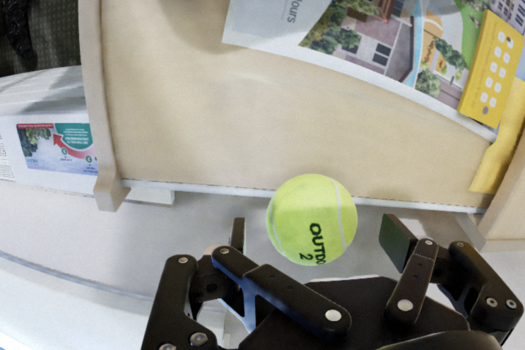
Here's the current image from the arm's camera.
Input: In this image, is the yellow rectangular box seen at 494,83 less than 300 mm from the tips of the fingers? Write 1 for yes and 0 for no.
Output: 1
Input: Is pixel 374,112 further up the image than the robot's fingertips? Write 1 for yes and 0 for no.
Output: 1
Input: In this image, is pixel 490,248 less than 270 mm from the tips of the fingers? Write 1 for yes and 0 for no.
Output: 1
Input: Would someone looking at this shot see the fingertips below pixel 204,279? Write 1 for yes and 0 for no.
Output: 0
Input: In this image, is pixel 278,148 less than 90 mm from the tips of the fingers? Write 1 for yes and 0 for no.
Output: 1
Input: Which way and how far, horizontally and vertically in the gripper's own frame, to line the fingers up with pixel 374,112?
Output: 49 mm to the right, 71 mm up
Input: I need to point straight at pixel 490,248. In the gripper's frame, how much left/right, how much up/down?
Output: 205 mm to the right, 45 mm down
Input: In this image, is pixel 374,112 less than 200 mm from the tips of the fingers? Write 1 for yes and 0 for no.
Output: 1
